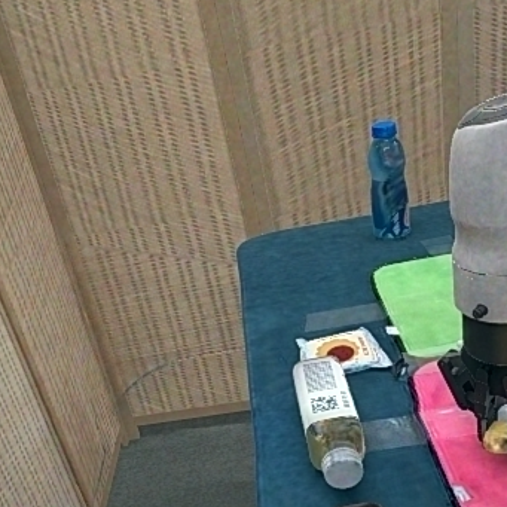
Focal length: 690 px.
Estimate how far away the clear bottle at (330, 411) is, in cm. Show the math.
True size ~ 5.9 cm
Opposite edges: (302, 417), (355, 406)
Size in the image = sqrt((355 - 302)**2 + (417 - 406)**2) = 54 px
Depth = focal length * true size / size in the image = 690 * 5.9 / 54 = 75.4 cm
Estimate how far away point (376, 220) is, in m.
1.240
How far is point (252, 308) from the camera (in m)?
1.113
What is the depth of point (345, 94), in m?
1.605
